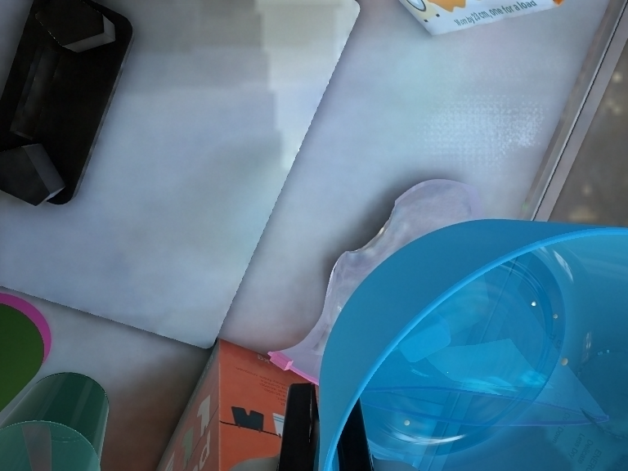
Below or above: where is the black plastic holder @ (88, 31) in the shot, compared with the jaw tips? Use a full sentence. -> The black plastic holder @ (88, 31) appears above the jaw tips in the shot.
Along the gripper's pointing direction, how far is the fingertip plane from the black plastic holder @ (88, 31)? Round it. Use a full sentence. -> Looking down the gripper's axis, the fingertips are behind the black plastic holder @ (88, 31) by 19 centimetres.
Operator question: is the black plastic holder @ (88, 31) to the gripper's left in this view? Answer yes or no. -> Yes.
